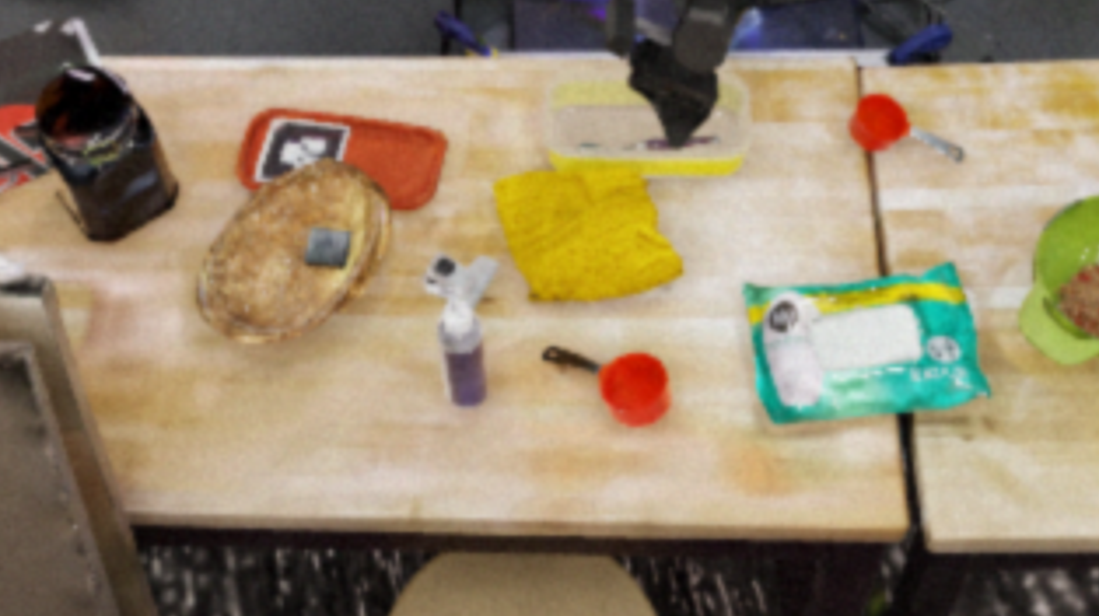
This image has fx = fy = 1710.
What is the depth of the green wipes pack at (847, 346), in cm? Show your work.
Physical size ≈ 23.3 cm
Opposite edges: (756, 356), (976, 332)
Size in pixels = sqrt((976 - 756)^2 + (356 - 332)^2) = 221 px
Depth = focal length * physical size / size in pixels = 1710 * 23.3 / 221 = 180.3 cm
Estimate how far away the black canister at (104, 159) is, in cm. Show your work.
Physical size ≈ 21.2 cm
Opposite edges: (59, 68), (139, 228)
Size in pixels = sqrt((139 - 59)^2 + (228 - 68)^2) = 179 px
Depth = focal length * physical size / size in pixels = 1710 * 21.2 / 179 = 202.5 cm
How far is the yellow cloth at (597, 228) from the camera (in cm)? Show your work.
Physical size ≈ 16.9 cm
Opposite edges: (511, 250), (657, 214)
Size in pixels = sqrt((657 - 511)^2 + (250 - 214)^2) = 150 px
Depth = focal length * physical size / size in pixels = 1710 * 16.9 / 150 = 192.7 cm
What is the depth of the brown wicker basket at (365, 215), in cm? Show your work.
Physical size ≈ 22.1 cm
Opposite edges: (244, 328), (344, 161)
Size in pixels = sqrt((344 - 244)^2 + (328 - 161)^2) = 195 px
Depth = focal length * physical size / size in pixels = 1710 * 22.1 / 195 = 193.8 cm
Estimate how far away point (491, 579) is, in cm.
204.0
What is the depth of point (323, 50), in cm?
338.9
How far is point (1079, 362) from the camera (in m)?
1.73
